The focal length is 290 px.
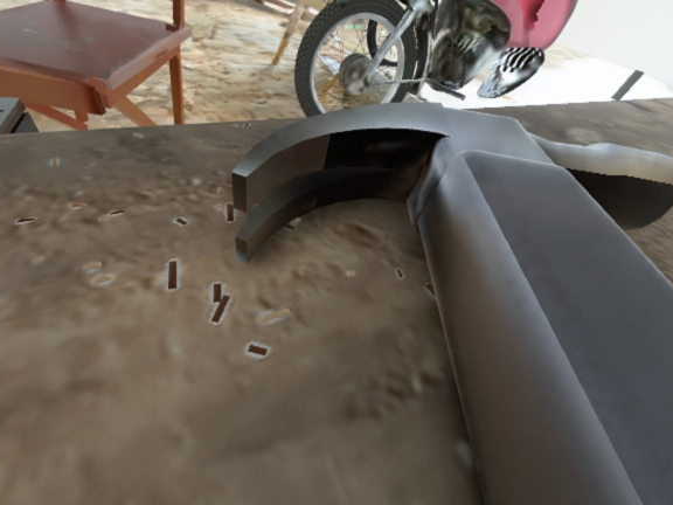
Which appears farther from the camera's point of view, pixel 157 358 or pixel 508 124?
pixel 508 124

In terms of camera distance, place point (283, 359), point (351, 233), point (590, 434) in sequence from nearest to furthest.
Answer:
point (590, 434) < point (283, 359) < point (351, 233)

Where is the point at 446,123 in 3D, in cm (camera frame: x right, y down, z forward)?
(3.2, -3.9, 9.3)

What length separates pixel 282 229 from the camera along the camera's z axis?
0.273 feet

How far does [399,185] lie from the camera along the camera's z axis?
0.330 ft

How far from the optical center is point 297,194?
0.082 meters

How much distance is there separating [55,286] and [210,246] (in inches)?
1.30

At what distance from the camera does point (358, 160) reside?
0.088m

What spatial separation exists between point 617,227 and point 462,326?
0.120 ft

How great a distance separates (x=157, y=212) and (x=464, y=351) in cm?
8.2

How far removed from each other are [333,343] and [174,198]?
0.202 feet

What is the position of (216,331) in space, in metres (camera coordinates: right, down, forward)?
(-0.026, 0.017, 0.059)

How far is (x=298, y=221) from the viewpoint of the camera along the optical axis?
0.286ft

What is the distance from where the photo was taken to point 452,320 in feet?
0.214

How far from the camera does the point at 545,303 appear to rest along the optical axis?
47 millimetres

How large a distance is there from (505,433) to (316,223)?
0.208 feet

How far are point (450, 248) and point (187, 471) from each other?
0.219ft

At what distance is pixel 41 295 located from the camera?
0.179ft

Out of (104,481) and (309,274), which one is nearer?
(104,481)

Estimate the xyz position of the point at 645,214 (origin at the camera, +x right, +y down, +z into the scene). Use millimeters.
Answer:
(97, -12, 104)

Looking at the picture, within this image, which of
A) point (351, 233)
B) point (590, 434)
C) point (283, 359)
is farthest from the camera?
point (351, 233)

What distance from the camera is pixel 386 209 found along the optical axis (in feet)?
0.331

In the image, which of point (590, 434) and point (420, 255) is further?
point (420, 255)
